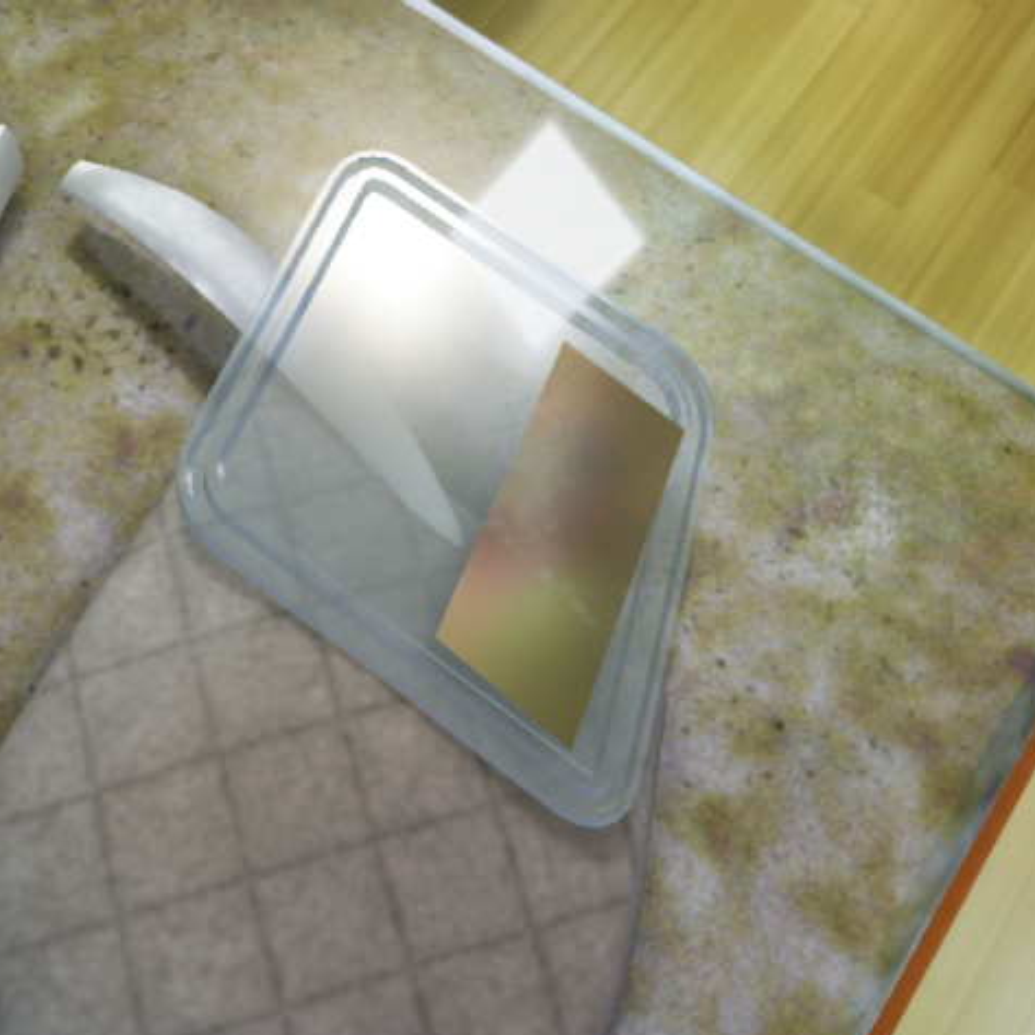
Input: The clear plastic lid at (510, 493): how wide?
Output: About 0.136 meters
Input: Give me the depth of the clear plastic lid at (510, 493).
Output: About 0.349 meters
